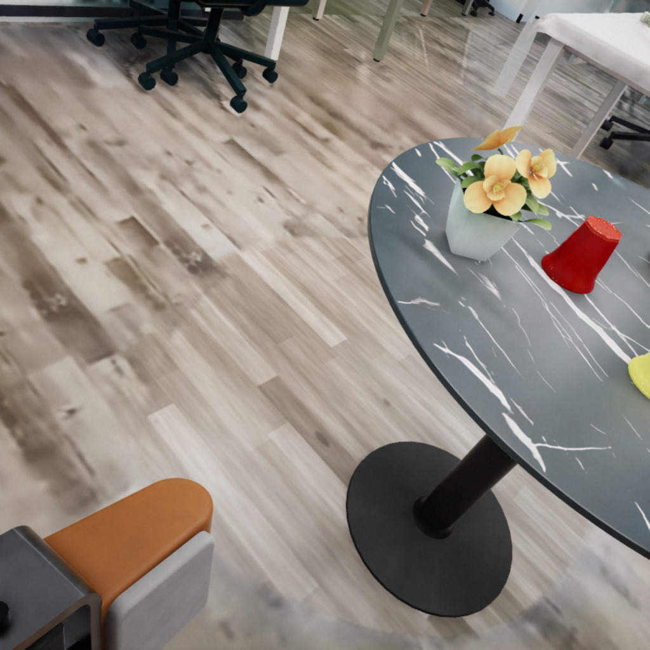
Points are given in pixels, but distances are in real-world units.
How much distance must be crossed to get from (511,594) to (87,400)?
100.2cm

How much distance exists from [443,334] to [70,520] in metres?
0.82

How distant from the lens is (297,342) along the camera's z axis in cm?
147.4

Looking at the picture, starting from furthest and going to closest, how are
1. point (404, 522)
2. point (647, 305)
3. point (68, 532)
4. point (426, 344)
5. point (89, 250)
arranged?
1. point (89, 250)
2. point (404, 522)
3. point (647, 305)
4. point (426, 344)
5. point (68, 532)

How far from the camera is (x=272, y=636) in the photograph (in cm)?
96.8

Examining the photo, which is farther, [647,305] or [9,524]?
[9,524]

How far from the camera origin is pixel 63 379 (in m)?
1.19

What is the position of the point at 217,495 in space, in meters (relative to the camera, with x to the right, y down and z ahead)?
(-0.221, 0.351, 1.115)

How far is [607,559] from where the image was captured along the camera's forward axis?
1.29 m

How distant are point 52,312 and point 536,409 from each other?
1.17 meters

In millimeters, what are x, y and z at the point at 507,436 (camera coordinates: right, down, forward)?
(163, 100, 485)

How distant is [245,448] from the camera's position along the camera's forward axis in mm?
1208

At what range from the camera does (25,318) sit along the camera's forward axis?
4.163 feet

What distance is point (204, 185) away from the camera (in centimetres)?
184.5

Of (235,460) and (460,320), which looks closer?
(460,320)

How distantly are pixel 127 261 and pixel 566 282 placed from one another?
117.8cm

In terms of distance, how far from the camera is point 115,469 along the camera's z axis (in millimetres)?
1089
